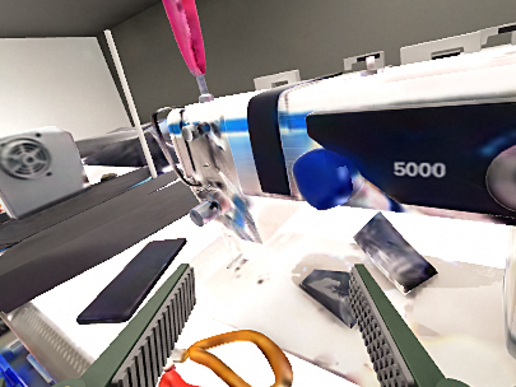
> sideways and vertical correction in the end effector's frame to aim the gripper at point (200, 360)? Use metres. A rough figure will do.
The in-plane displacement from the gripper axis to point (200, 360) amounts to 0.07 metres to the left and 0.13 metres down.
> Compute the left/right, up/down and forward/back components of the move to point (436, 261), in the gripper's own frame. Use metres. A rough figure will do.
In the gripper's frame, the offset from the fingertips to point (436, 261) is 0.19 metres to the right, 0.08 metres down and 0.15 metres forward.
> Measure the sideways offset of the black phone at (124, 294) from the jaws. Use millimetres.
Roughly 211 millimetres to the left for the black phone at (124, 294).
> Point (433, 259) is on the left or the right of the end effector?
From what I can see, right.
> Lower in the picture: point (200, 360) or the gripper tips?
In the picture, point (200, 360) appears lower than the gripper tips.
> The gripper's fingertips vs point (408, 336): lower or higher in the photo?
The gripper's fingertips are higher in the photo.
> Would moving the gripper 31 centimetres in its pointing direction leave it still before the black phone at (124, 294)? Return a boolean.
false
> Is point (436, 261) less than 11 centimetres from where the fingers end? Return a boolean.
false
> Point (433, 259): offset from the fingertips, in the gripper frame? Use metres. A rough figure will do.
In the end effector's own frame, reaching point (433, 259) takes a move of 0.19 metres to the right, 0.07 metres down and 0.16 metres forward.
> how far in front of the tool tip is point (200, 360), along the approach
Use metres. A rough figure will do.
About 0.07 metres along the axis.
